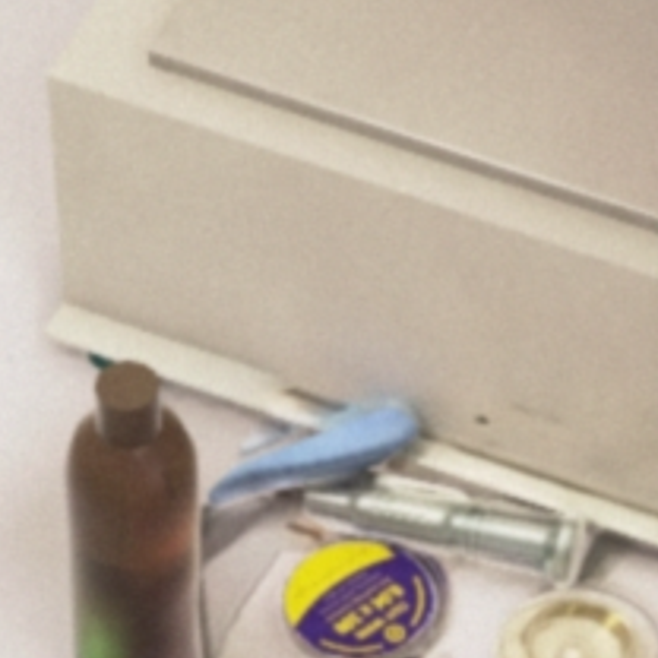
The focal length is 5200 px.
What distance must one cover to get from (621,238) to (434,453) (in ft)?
0.427

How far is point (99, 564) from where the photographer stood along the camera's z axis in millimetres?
1627

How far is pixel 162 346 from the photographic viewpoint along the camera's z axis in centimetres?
178.6

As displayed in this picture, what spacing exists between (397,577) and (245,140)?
6.14 inches

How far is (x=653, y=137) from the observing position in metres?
1.679

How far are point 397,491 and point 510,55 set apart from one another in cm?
15.1

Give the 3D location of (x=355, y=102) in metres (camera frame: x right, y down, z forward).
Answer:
(0.009, -0.074, 1.691)

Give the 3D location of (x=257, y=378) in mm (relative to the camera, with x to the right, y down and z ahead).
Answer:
(-24, 17, 1776)

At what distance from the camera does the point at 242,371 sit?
1.778 metres

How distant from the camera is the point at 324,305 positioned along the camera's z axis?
68.39 inches

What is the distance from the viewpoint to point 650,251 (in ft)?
5.441

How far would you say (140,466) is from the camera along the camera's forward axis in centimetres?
159.8

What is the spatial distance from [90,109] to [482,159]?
13.6 centimetres

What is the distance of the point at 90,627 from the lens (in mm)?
1656

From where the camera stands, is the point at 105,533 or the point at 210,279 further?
the point at 210,279

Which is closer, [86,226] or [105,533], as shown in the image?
[105,533]
